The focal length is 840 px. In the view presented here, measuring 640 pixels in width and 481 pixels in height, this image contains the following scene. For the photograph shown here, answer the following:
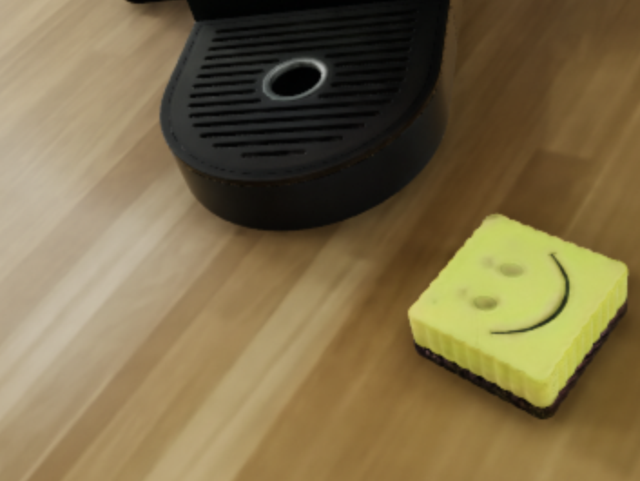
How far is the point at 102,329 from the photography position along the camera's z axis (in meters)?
0.32

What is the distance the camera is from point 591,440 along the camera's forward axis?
0.25 meters

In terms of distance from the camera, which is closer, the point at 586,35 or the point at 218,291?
the point at 218,291

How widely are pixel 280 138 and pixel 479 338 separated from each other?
0.12 m

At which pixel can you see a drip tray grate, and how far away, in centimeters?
(207, 118), 34.5 centimeters

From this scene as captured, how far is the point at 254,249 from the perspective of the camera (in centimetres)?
33.1

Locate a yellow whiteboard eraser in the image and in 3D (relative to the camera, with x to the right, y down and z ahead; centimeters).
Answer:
(523, 347), at (6.0, 3.2, 24.8)

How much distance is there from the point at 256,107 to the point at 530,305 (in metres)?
0.14

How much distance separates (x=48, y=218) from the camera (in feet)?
1.23

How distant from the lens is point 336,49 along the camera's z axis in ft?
1.17

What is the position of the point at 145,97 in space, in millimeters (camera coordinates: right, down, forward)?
(-86, -71, 420)

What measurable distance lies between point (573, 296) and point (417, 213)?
0.274 feet

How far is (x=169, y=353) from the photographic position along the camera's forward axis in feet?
1.00

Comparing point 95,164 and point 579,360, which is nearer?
point 579,360

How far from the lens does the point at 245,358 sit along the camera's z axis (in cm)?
29.6

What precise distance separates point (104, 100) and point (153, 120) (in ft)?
0.12

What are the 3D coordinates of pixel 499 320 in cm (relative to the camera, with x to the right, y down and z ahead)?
(5.5, 2.4, 25.6)

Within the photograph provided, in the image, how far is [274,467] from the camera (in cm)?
26.5

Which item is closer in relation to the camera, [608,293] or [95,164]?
[608,293]
